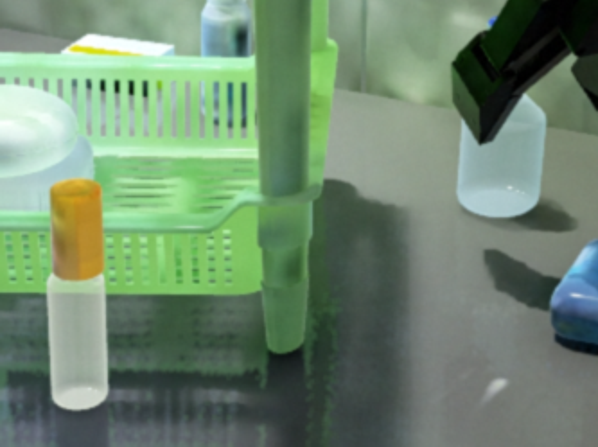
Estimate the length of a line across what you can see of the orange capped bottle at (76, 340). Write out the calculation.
Real size ≈ 2.1 cm
Edge pixels: (50, 341), (105, 339)
Apparent size = √((105 − 50)² + (341 − 339)²) = 55 px
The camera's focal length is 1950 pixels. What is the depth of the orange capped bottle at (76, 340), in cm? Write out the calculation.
Distance from the camera = focal length × real size / apparent size = 1950 × 2.1 / 55 = 74.5 cm
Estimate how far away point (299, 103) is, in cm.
77.6
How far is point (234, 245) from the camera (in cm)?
80.6
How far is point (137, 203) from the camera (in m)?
0.901
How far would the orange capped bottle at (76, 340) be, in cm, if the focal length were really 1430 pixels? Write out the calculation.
Distance from the camera = focal length × real size / apparent size = 1430 × 2.1 / 55 = 54.6 cm
